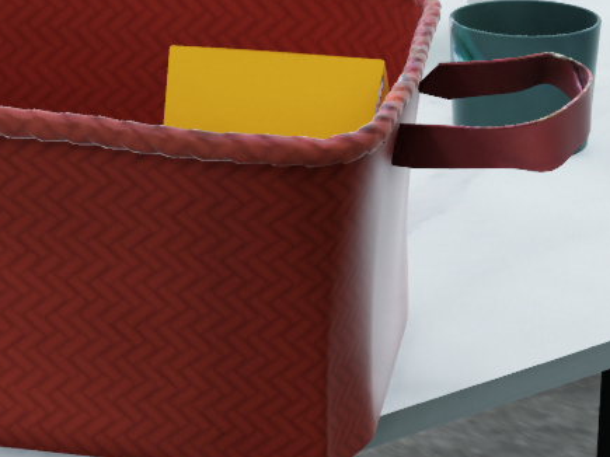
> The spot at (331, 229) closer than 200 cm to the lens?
Yep
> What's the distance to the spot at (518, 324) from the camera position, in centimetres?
116.0 cm
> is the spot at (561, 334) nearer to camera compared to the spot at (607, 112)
Yep
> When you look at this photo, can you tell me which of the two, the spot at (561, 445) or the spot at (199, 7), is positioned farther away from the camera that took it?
The spot at (561, 445)
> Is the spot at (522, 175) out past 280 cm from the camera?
Nope
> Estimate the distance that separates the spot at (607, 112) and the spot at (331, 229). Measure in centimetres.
62.4 cm
